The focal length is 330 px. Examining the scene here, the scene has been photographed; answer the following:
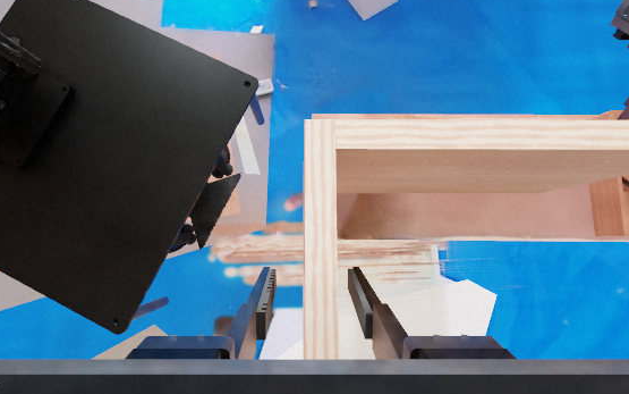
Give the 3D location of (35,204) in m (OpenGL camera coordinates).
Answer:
(-0.485, -0.014, -0.551)

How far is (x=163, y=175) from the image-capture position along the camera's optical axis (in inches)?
22.22

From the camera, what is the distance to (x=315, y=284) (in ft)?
0.482

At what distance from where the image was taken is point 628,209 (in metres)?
0.278

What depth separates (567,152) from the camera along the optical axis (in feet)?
0.544

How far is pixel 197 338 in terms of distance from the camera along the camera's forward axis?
90 mm

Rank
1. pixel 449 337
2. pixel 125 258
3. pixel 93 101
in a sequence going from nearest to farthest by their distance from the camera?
pixel 449 337
pixel 125 258
pixel 93 101

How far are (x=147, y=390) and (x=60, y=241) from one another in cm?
62.4

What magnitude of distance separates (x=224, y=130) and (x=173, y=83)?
0.132 m

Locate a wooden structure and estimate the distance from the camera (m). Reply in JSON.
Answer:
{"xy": [462, 216], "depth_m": 0.302}

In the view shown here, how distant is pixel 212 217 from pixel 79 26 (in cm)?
44.7

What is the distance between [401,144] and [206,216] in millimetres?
653

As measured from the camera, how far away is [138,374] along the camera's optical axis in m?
0.071

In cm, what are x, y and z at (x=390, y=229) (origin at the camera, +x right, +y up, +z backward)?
(6.9, -3.0, -29.8)

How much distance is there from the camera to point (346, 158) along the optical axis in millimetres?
173

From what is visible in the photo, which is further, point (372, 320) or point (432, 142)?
point (432, 142)

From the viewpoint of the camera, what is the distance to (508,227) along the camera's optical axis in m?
0.302

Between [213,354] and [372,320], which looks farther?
[372,320]
